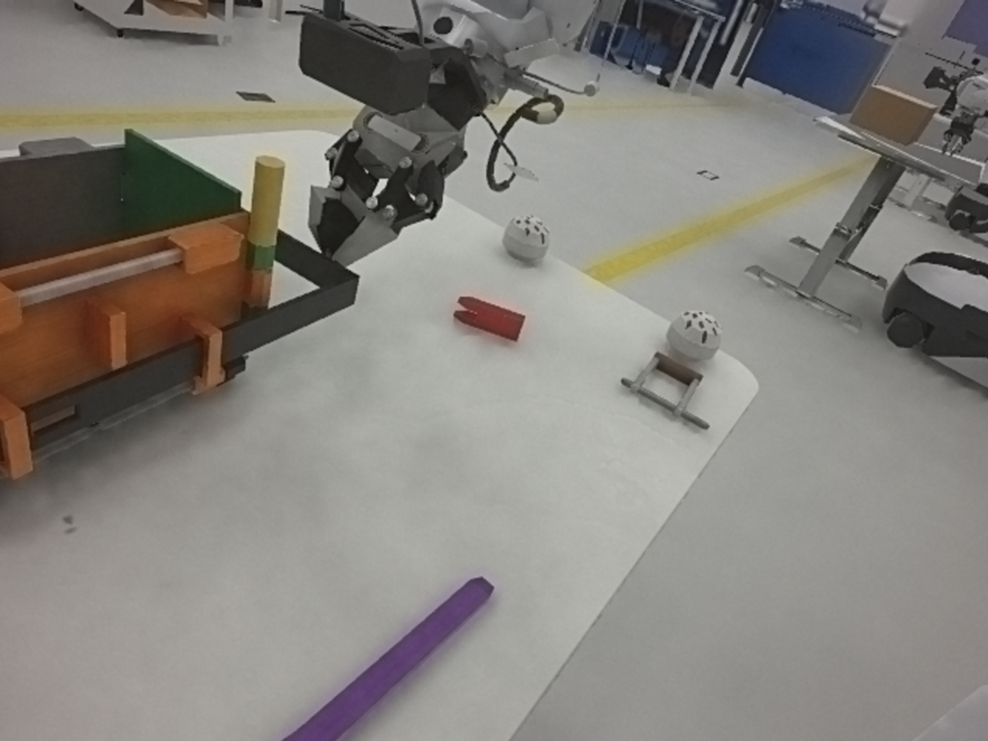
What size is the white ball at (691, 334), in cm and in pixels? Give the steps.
Actual size ≈ 4.7 cm
Endpoints: (671, 324), (719, 348)
Size in pixels = √((719 - 671)² + (348 - 324)²) = 54 px
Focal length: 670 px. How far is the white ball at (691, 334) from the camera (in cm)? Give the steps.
Depth = focal length · actual size / size in pixels = 670 · 4.7 / 54 = 58.3 cm
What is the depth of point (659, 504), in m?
0.43
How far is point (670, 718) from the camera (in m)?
1.06
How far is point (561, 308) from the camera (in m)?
0.62
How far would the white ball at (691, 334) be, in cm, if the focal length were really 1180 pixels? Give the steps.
Depth = focal length · actual size / size in pixels = 1180 · 4.7 / 54 = 102.7 cm
